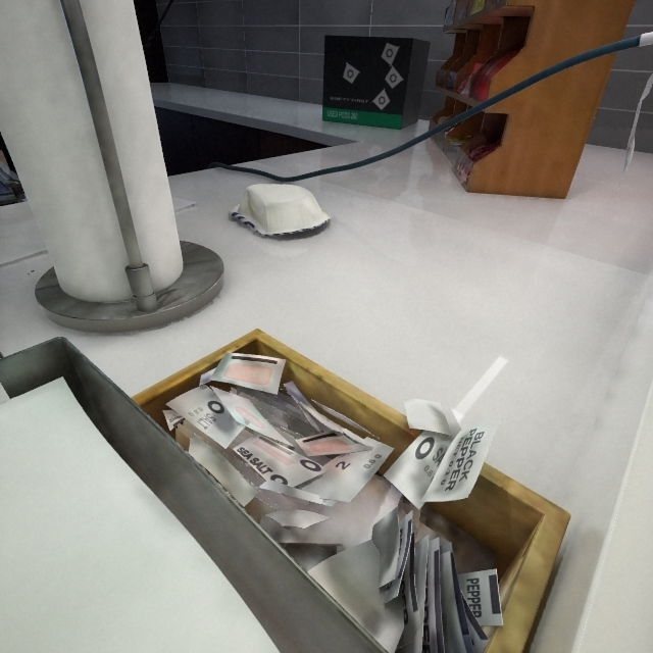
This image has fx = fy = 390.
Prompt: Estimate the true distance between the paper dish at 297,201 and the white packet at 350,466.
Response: about 421 mm

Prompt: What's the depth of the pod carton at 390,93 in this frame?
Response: about 1279 mm

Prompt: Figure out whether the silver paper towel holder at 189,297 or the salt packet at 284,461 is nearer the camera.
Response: the salt packet

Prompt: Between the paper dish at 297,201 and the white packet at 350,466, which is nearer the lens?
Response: the white packet

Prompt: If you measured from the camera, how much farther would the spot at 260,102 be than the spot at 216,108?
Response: about 255 mm

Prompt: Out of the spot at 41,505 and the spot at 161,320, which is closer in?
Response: the spot at 41,505

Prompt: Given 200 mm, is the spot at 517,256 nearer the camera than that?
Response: no

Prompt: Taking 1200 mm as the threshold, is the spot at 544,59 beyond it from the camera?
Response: no

